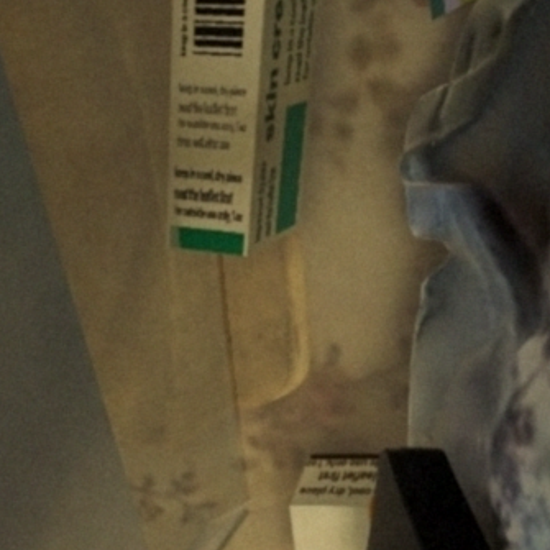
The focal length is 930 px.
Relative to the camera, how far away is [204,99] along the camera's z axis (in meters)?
0.243

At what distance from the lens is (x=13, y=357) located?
0.175m

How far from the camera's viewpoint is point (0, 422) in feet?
0.559

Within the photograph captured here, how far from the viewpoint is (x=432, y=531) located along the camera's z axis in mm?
90

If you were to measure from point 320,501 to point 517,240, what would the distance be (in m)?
0.105

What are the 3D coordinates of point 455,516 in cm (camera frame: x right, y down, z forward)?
(1.7, 2.3, 9.3)

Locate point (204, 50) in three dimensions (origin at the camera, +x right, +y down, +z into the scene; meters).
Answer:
(-0.018, -0.057, 0.238)

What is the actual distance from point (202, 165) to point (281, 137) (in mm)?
24

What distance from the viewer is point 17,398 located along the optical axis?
6.89 inches

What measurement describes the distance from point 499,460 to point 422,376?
0.176ft

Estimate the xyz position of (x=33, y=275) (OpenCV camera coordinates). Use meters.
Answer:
(-0.048, 0.000, 0.181)

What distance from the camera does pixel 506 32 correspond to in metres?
0.227

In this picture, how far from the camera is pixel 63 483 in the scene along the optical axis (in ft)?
0.611

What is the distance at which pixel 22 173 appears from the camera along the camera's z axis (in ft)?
0.589

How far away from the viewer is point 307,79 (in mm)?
263

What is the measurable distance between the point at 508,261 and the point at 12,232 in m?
0.124

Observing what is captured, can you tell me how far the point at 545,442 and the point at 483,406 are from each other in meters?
0.031

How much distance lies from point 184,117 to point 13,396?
10.0cm
